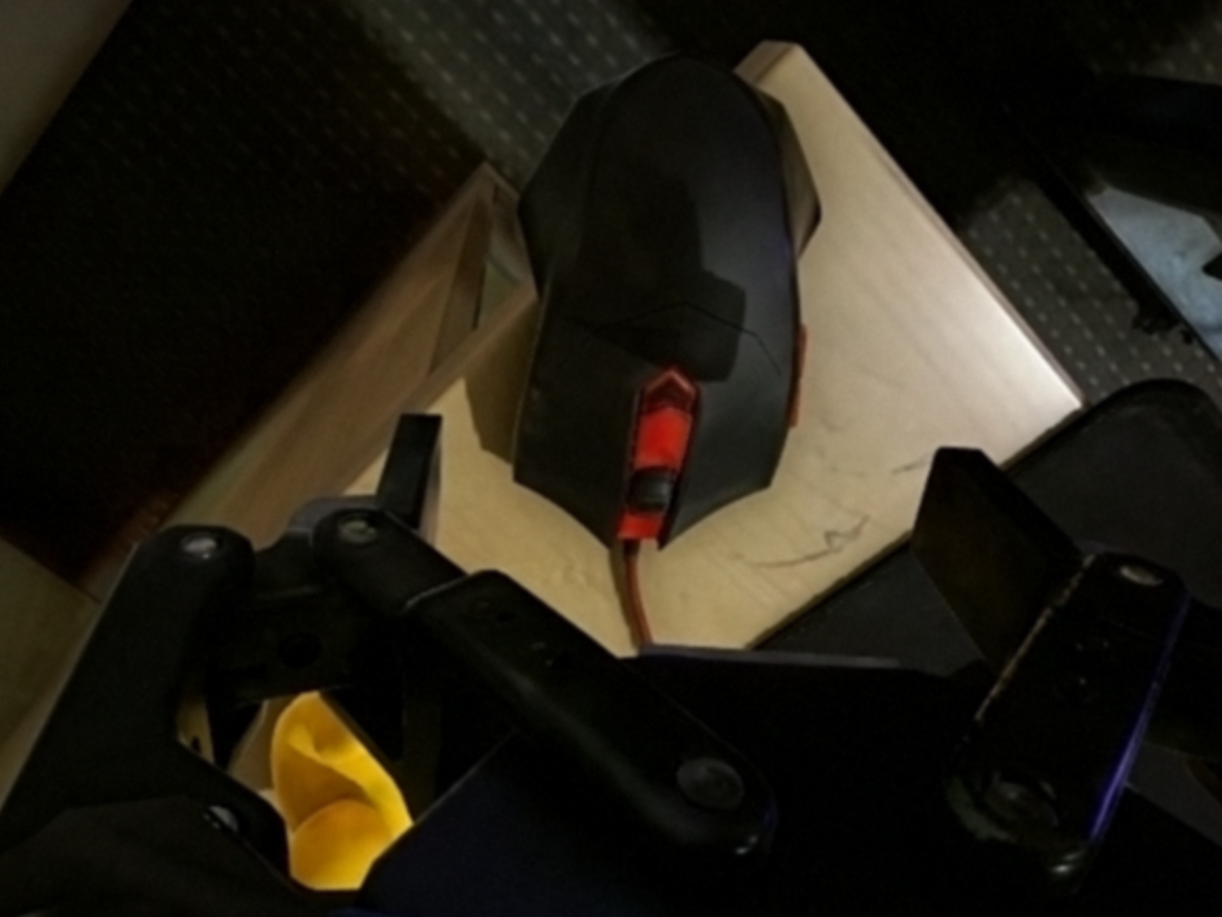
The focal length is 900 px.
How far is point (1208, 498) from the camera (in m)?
0.24
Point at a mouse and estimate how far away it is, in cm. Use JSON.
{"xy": [670, 287], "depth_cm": 18.6}
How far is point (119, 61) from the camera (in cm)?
91.2
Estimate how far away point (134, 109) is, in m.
0.93
